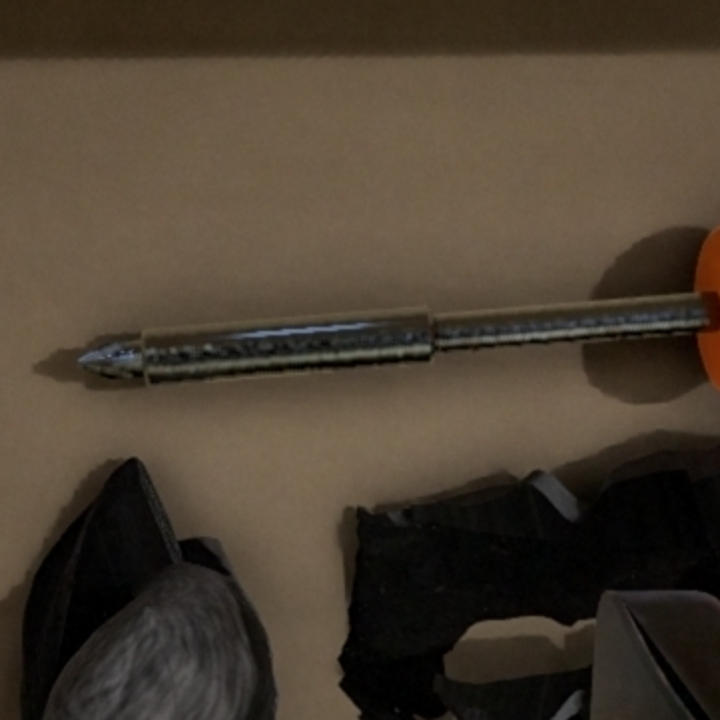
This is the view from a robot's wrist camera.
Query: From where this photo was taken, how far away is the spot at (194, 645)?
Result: 8.2 inches
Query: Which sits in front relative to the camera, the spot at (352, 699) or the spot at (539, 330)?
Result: the spot at (539, 330)
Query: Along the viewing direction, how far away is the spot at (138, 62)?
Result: 8.8 inches
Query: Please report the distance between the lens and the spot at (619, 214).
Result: 9.2 inches
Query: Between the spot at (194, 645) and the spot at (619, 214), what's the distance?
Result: 4.0 inches
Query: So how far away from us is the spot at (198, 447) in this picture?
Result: 9.5 inches
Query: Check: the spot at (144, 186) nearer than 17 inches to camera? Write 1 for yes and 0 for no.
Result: 1
